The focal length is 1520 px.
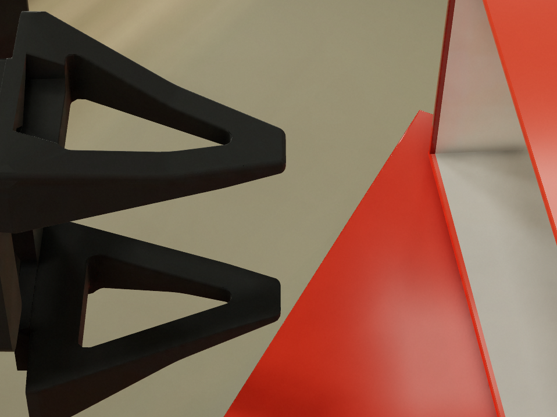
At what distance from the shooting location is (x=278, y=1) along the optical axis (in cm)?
207.6

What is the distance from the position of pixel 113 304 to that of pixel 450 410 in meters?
1.195

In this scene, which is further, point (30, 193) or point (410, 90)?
point (410, 90)

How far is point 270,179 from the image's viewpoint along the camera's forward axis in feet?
6.024

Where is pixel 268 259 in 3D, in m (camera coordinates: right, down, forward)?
(-0.012, 0.059, 1.746)

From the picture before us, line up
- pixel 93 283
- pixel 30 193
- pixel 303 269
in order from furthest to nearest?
pixel 303 269 → pixel 93 283 → pixel 30 193

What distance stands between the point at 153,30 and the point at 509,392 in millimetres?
1553

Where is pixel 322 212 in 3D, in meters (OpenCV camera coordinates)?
(0.052, 0.005, 1.800)

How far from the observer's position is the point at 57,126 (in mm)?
399

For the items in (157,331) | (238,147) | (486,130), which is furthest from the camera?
(486,130)

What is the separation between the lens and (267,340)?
1664mm

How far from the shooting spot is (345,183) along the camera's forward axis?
1.836 m

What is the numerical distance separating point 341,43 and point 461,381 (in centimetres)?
151.4

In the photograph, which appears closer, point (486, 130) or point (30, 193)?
point (30, 193)

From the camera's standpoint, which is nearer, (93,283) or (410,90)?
(93,283)

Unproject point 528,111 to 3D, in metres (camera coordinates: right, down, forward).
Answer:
(0.076, -0.029, 0.460)

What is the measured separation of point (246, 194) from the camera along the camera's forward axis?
181.8 centimetres

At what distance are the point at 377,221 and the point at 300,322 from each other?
6.0 centimetres

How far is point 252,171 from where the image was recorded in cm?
40.3

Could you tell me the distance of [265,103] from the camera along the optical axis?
193.2 cm

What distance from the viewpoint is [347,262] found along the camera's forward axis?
0.570 meters

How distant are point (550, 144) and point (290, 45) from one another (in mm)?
1576
